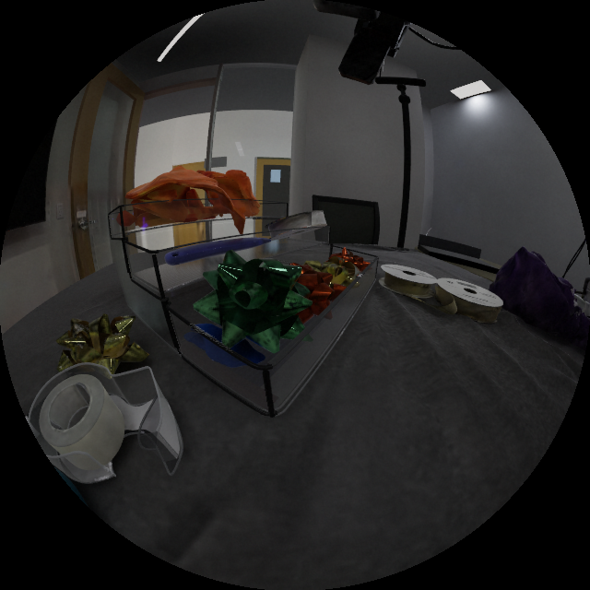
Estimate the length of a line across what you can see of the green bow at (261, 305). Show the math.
True span ≈ 4.8 cm
Opposite edges: (211, 291), (299, 316)
Span in pixels = sqrt((299 - 211)^2 + (316 - 291)^2) = 91 px
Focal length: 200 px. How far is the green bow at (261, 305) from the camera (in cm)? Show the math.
Distance from the camera = focal length * true span / span in pixels = 200 * 4.8 / 91 = 10.5 cm
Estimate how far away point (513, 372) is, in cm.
8.4
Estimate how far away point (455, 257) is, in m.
0.607
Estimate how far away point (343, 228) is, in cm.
119.7
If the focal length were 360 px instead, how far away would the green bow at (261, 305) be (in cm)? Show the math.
Distance from the camera = focal length * true span / span in pixels = 360 * 4.8 / 91 = 19.0 cm
